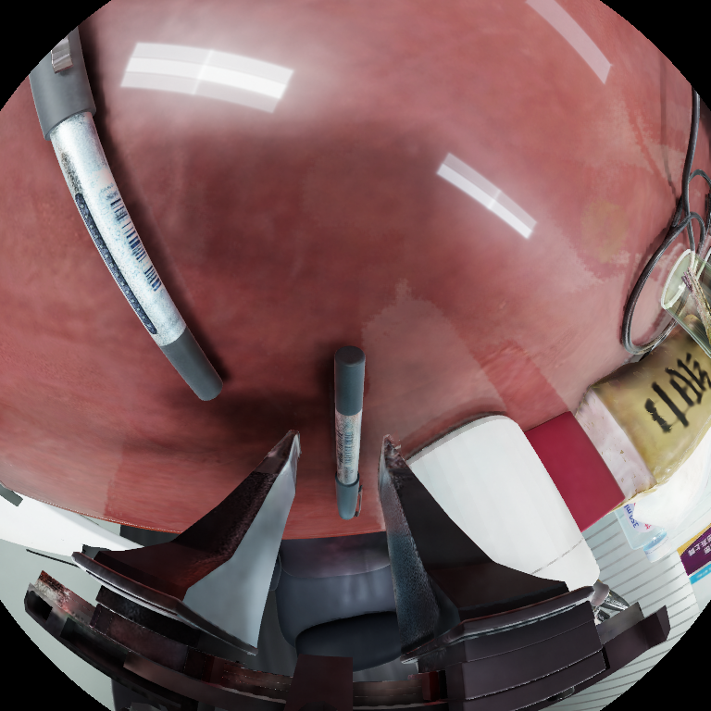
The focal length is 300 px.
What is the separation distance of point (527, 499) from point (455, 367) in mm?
65

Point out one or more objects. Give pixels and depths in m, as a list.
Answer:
- black cable (663, 247): 0.078 m
- pen (352, 365): 0.080 m

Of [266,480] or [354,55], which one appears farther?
[266,480]

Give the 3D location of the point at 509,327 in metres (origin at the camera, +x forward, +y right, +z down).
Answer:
(0.099, 0.057, -0.010)

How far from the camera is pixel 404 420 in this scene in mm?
122

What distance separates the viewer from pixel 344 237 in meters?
0.065

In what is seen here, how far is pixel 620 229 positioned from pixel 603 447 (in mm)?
163

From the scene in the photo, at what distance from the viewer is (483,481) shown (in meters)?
0.110

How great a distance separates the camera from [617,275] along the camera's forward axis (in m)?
0.095

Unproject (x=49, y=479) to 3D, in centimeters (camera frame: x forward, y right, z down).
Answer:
(10.1, -18.9, 7.6)

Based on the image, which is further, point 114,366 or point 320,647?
point 320,647

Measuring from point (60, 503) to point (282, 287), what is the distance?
0.244 m

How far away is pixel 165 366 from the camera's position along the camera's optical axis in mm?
76

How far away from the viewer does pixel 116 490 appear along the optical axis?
4.64 inches

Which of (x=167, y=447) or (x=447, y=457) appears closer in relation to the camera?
(x=167, y=447)

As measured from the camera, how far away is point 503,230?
0.072m

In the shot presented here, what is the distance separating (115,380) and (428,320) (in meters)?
0.102

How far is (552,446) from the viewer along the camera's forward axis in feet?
0.518
